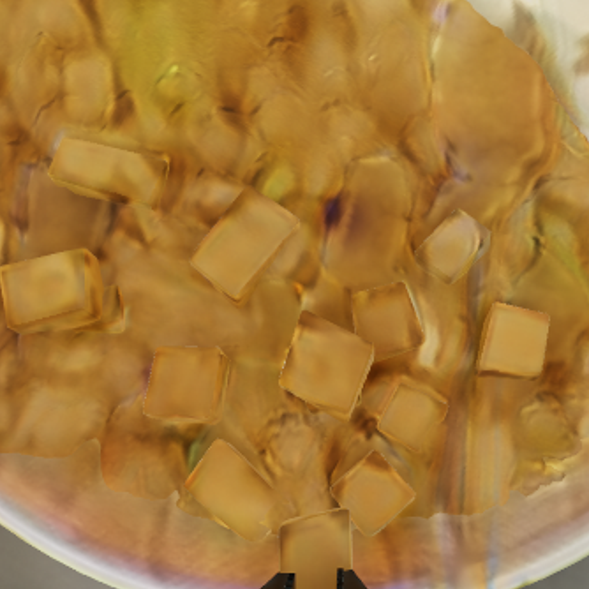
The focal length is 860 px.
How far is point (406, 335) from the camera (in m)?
0.214
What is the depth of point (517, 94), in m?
0.251
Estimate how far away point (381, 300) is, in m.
0.215
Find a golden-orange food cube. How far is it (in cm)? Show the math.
Location: (313, 544)
Opposite edges: (278, 566), (352, 562)
Size in pixels = sqrt((352 - 278)^2 + (566 - 562)^2) = 74 px
Actual size: about 1.3 cm
Distance from the camera = focal length * actual size / size in pixels = 860 * 1.3 / 74 = 15.1 cm
